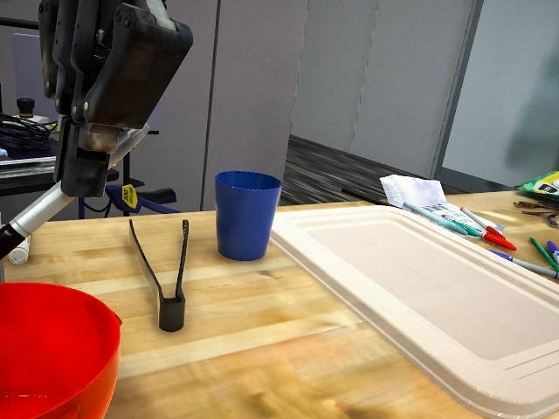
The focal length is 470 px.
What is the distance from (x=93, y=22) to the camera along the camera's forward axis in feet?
0.707

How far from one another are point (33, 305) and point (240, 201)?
259 mm

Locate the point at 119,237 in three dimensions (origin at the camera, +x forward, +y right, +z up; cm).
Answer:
(59.0, -20.3, -3.6)

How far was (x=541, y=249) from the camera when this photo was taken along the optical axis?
72.2cm

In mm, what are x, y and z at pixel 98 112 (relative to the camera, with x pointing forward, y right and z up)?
(212, -82, 44)

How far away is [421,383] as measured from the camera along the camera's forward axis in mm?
392

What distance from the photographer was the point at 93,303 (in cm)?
30.5

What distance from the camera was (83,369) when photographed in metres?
0.314

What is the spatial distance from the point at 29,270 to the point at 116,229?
0.460 ft

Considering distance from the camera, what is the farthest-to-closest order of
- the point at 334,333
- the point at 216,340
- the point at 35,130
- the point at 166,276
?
1. the point at 35,130
2. the point at 166,276
3. the point at 334,333
4. the point at 216,340

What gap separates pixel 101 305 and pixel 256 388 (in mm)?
138

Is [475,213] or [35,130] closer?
[475,213]

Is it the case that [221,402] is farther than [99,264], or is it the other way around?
[99,264]

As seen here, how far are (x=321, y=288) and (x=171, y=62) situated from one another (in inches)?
14.61

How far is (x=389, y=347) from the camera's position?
1.427ft

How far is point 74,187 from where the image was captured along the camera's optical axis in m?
0.244

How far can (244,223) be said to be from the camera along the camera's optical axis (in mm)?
544
